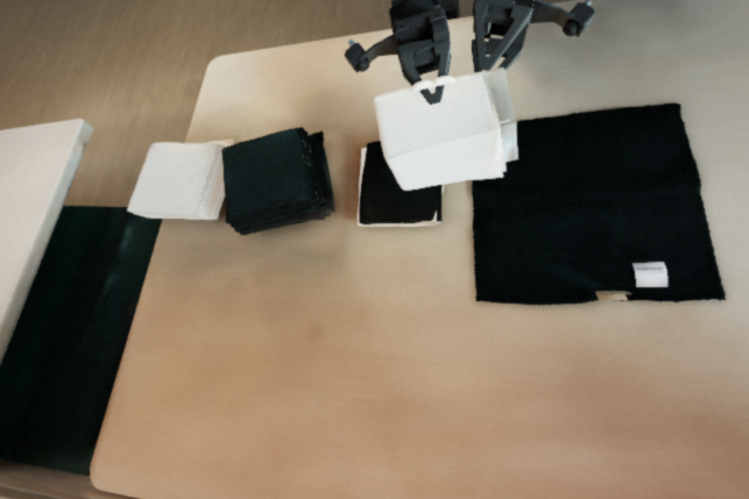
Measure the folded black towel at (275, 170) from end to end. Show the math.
True span ≈ 14.8 cm
Edge pixels: (223, 183), (308, 163)
Span in pixels = √((308 - 223)² + (183 - 163)²) = 87 px
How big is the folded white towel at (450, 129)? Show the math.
True span ≈ 17.2 cm
Edge pixels: (379, 140), (515, 120)
Span in pixels = √((515 - 379)² + (140 - 120)²) = 137 px
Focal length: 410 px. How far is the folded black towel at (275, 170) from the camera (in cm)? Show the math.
Distance from the camera = focal length × true span / span in pixels = 410 × 14.8 / 87 = 69.7 cm
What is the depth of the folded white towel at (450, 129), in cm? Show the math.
Distance from the camera = focal length × true span / span in pixels = 410 × 17.2 / 137 = 51.5 cm
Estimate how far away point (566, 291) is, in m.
0.58
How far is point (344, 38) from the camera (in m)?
0.90
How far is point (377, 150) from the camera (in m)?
0.73
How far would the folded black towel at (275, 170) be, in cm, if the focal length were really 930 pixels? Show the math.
Distance from the camera = focal length × true span / span in pixels = 930 × 14.8 / 87 = 158.2 cm
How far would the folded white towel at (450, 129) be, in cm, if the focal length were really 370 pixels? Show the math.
Distance from the camera = focal length × true span / span in pixels = 370 × 17.2 / 137 = 46.5 cm
